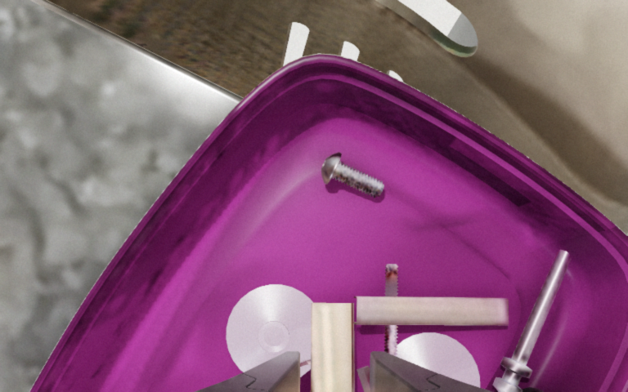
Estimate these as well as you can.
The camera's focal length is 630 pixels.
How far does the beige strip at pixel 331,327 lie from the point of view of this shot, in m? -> 0.185 meters
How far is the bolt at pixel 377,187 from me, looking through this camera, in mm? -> 189 millimeters
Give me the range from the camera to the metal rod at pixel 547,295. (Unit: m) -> 0.187 meters
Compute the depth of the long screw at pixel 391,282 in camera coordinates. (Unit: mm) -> 188 millimeters
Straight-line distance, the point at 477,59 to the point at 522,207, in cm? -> 7.2 centimeters
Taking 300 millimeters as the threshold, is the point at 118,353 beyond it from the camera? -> no
